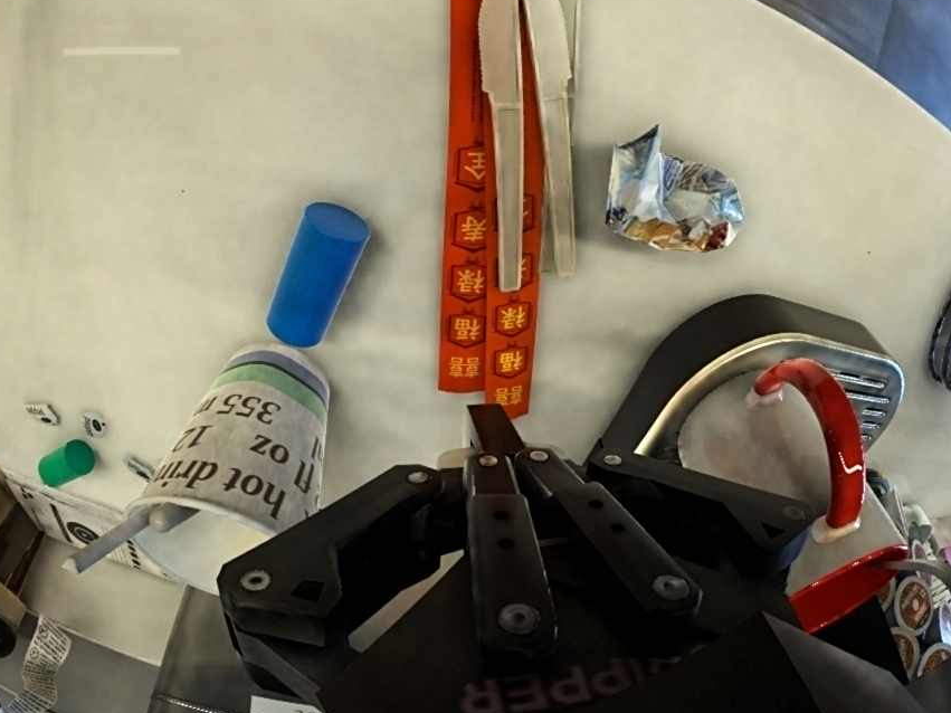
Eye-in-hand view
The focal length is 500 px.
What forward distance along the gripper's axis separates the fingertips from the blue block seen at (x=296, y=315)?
6.1 cm

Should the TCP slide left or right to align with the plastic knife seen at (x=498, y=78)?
right

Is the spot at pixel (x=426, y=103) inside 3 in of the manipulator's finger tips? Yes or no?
no

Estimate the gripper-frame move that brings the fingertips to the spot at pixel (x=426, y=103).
left: 1.4 cm; up: 11.7 cm; forward: 5.1 cm

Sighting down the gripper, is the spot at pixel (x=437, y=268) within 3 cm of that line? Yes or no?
no

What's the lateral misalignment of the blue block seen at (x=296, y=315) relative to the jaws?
left: 7.0 cm

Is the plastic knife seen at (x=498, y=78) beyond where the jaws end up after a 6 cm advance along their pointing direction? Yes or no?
no

